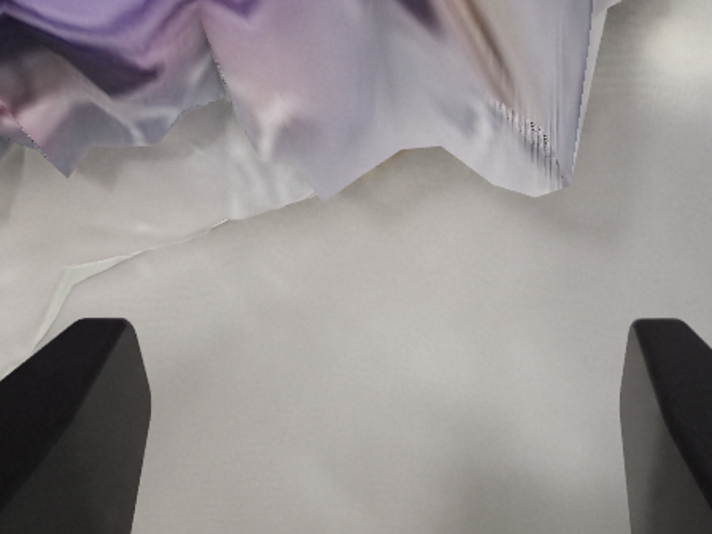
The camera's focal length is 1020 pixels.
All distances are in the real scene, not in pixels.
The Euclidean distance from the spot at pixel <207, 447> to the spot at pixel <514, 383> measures 5.8 cm.
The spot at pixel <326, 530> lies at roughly 19.2 cm from the camera.
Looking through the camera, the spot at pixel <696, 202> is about 17.1 cm away.
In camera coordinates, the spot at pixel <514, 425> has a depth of 18.3 cm.
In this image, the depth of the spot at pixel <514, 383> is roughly 18.2 cm.
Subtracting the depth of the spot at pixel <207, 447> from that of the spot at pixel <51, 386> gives -11.8 cm.
